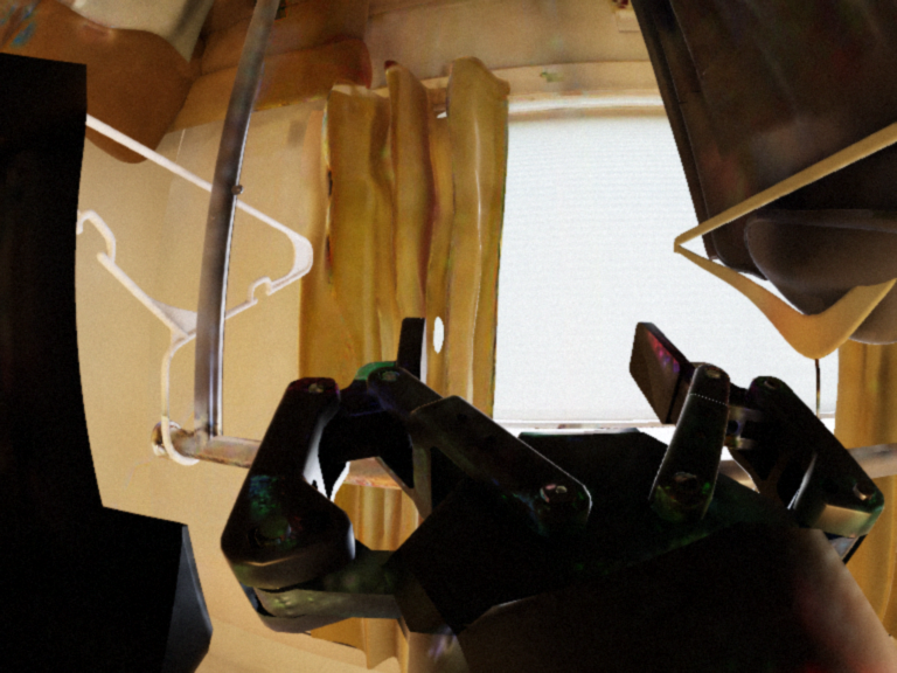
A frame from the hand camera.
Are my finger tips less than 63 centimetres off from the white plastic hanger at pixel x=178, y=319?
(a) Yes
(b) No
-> a
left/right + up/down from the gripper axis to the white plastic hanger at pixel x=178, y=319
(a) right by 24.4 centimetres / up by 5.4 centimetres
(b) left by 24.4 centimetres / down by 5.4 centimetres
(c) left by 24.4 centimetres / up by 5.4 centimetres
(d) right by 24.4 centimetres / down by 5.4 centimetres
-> b
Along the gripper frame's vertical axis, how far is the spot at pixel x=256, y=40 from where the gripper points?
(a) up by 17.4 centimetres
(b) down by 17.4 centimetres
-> a
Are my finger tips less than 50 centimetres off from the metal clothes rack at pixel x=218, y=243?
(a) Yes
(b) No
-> a
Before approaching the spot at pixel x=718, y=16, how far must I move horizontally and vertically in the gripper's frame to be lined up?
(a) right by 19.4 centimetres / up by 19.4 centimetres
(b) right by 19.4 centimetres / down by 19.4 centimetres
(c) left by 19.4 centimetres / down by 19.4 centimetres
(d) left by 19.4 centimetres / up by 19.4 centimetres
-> a
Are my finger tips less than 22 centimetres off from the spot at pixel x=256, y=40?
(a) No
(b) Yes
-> a
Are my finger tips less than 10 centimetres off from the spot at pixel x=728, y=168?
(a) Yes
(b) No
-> b
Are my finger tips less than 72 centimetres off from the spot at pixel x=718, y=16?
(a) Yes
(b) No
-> a
